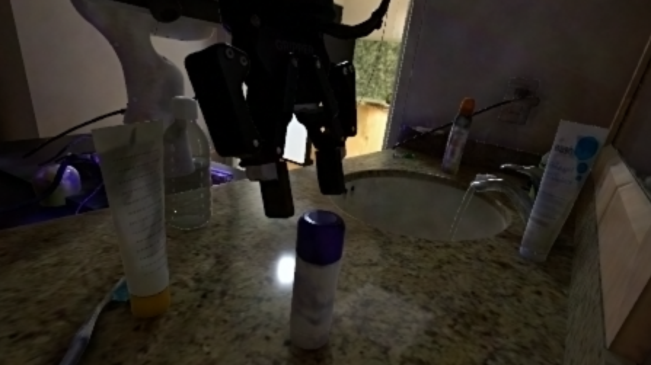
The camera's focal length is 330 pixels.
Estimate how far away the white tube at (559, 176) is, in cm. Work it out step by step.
Actual size ≈ 17.9 cm
Edges: (525, 248), (585, 125)
Apparent size = √((585 - 525)² + (248 - 125)²) = 137 px
Distance = focal length × actual size / apparent size = 330 × 17.9 / 137 = 43.1 cm
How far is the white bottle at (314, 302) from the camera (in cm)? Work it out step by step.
Actual size ≈ 3.4 cm
Edges: (291, 299), (333, 305)
Apparent size = √((333 - 291)² + (305 - 299)²) = 42 px
Distance = focal length × actual size / apparent size = 330 × 3.4 / 42 = 26.7 cm
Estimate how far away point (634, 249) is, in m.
0.23
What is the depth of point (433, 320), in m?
0.33
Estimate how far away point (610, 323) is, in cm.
21.9
